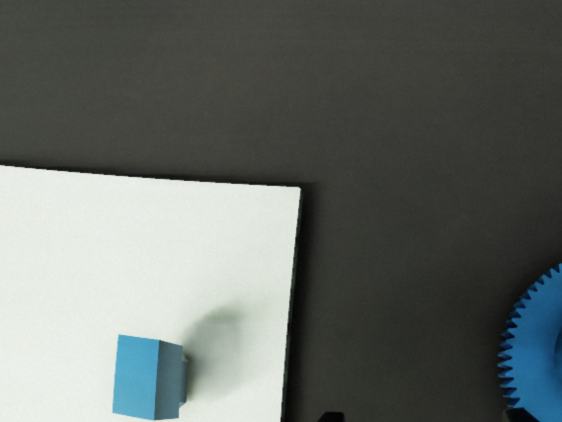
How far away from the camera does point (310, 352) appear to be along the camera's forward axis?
6.01 inches

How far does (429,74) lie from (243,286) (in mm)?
98

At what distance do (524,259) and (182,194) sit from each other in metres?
0.11

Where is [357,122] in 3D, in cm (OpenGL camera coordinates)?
(2.6, 3.1, -17.5)

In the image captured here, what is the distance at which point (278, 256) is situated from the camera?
0.16 m

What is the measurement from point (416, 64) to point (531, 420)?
132 millimetres

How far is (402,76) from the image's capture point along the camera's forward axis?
0.582 feet

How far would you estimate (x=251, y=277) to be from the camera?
0.516 ft

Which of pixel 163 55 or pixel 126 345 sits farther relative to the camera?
pixel 163 55

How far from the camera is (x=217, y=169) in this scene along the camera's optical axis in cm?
17.9

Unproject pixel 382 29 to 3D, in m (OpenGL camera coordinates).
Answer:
(0.038, 0.069, -0.186)

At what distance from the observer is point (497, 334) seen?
0.14 metres

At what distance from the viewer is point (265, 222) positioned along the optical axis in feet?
0.53

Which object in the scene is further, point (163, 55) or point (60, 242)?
point (163, 55)

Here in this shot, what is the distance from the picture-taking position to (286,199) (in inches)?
6.43

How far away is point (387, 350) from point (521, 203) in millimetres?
64

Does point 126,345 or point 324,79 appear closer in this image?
point 126,345
